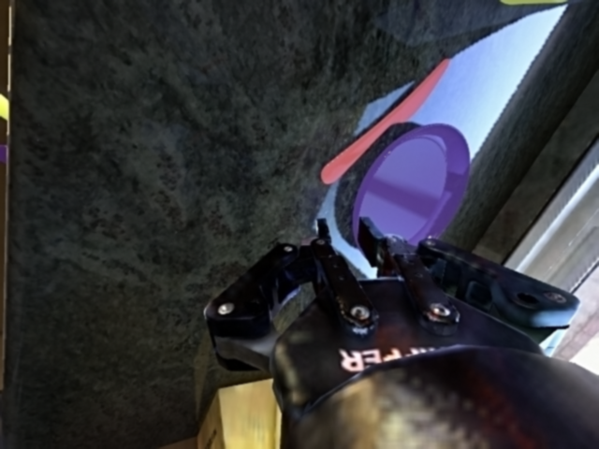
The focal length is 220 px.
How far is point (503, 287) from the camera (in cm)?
8.5
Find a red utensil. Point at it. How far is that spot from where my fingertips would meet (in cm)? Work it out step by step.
Where the fingertips would meet: at (342, 229), depth ≈ 17.1 cm
Red utensil: at (423, 92), depth ≈ 22.6 cm
Forward = object depth - fingertip depth = 22.6 - 17.1 = 5.5 cm
Right of the fingertips ≈ 9.4 cm
Down from the fingertips ≈ -14.0 cm
Total distance = sqrt(forward^2 + right^2 + down^2) = sqrt(5.5^2 + 9.4^2 + (-14.0)^2) = 17.7 cm
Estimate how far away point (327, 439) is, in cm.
3.7
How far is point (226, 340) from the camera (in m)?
0.08
